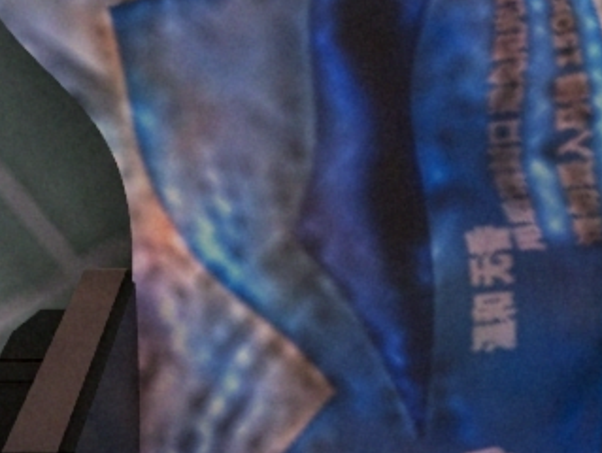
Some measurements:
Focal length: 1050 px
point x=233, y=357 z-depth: 12.1 cm.
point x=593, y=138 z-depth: 10.5 cm.
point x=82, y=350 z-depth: 11.2 cm.
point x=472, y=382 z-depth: 11.3 cm.
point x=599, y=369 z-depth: 11.5 cm.
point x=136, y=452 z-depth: 12.6 cm.
